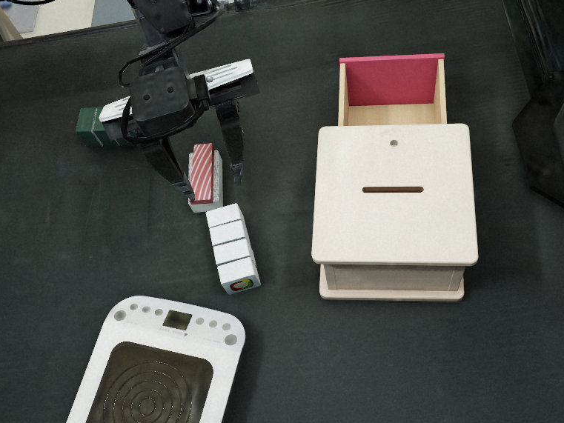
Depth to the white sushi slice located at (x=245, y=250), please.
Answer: about 0.699 m
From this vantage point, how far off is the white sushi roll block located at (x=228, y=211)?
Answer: about 0.723 m
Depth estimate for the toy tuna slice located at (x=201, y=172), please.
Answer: about 0.756 m
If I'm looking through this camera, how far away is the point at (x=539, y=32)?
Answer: about 0.802 m
